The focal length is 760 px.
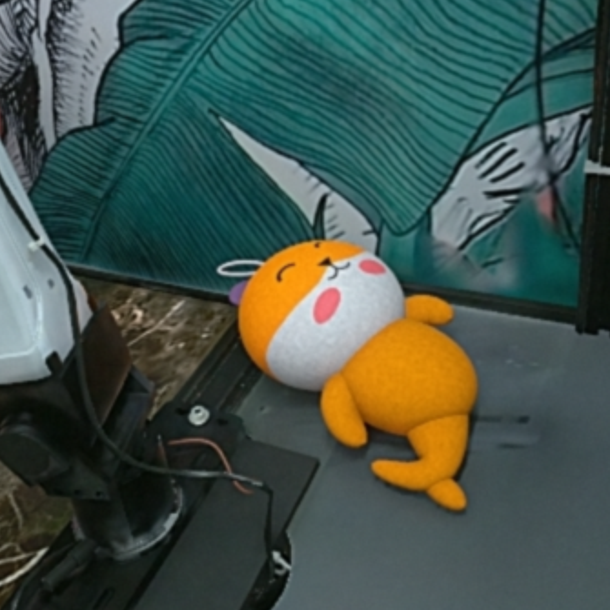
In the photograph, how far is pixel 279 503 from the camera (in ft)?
1.695

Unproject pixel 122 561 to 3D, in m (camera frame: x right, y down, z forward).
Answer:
(-0.111, 0.152, 0.481)

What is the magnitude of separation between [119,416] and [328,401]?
14.4 cm

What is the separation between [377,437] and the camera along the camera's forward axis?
0.562m

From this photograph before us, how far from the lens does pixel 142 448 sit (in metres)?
0.469

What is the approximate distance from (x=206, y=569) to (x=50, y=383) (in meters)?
0.159

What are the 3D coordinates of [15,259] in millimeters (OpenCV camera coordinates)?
(-147, -24, 380)

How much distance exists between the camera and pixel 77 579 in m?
0.475

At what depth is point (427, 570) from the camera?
0.477m

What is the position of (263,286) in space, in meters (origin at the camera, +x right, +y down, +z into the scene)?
(-0.032, -0.015, 0.564)

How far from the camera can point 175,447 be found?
55.2 cm

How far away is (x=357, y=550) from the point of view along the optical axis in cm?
49.1

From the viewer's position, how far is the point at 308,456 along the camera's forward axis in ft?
1.790

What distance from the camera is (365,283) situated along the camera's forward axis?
55.4 centimetres

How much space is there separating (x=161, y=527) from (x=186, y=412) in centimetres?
11.0
